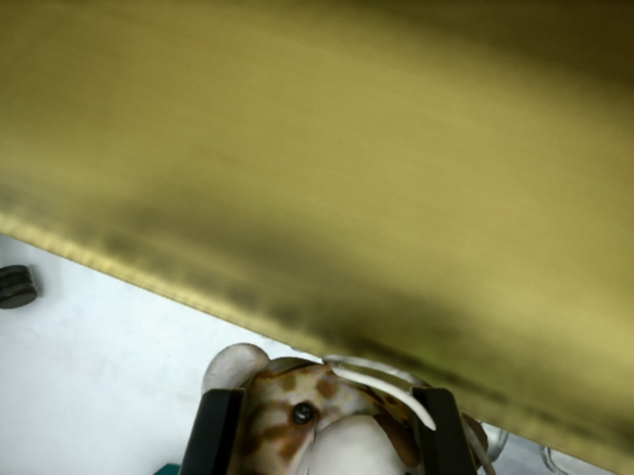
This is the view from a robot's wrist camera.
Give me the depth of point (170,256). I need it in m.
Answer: Estimated at 0.155 m.
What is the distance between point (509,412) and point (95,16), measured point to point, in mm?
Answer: 164 mm
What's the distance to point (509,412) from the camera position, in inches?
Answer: I'd estimate 5.5 in.
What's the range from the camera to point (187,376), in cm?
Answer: It's about 89.5 cm away.
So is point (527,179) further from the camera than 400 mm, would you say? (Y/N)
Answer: N
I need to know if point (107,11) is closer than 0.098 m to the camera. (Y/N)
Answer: N
